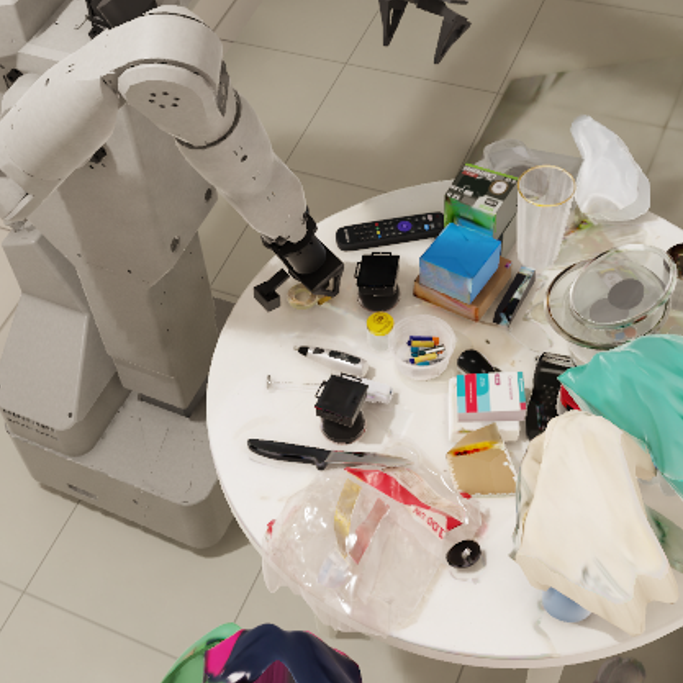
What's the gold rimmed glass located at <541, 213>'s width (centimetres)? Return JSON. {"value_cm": 7}
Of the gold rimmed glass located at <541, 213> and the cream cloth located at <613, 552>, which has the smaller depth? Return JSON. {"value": "cream cloth"}
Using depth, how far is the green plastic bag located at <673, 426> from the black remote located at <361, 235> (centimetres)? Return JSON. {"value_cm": 67}
